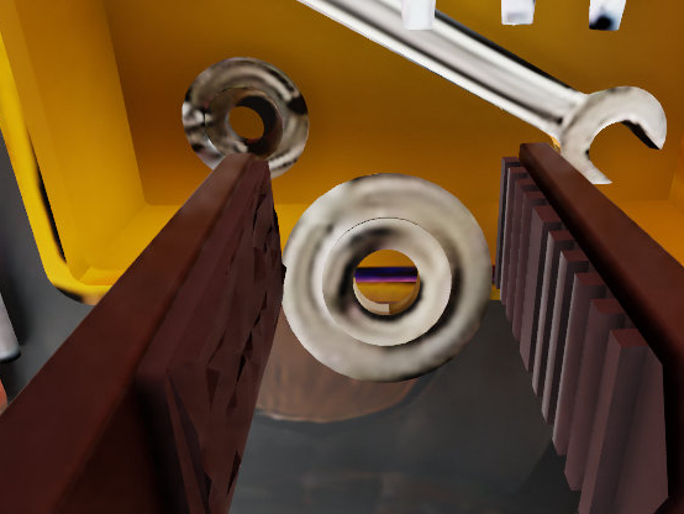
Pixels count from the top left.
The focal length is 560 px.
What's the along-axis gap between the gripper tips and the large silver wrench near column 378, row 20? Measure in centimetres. 6.2
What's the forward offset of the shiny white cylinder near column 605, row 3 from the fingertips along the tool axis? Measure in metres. 0.059
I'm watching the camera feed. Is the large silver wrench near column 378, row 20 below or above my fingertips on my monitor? above
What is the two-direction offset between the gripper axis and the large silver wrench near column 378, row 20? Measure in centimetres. 0.1 to the left, then 2.1 up
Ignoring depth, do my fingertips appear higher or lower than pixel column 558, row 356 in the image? higher
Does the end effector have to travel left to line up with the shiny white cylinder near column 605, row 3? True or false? false
